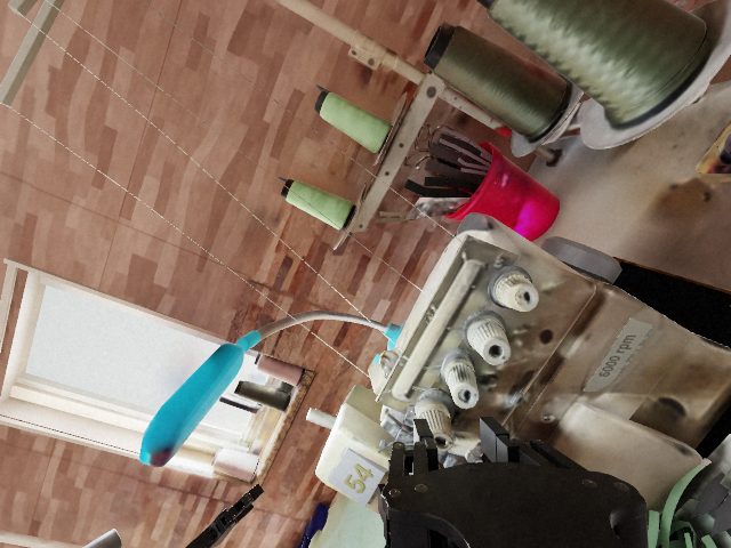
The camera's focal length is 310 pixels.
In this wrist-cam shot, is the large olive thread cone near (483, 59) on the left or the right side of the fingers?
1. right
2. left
1. right
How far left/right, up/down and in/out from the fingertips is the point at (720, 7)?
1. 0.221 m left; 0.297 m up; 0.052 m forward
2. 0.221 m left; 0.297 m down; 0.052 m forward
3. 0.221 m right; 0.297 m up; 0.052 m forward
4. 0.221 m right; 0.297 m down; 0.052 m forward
3. 0.221 m right; 0.297 m up; 0.052 m forward
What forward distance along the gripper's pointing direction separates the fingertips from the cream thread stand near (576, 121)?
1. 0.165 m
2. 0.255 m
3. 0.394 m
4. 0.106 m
1. 0.165 m
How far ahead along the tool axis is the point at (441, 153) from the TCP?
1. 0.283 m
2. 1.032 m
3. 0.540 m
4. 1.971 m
1. 0.283 m
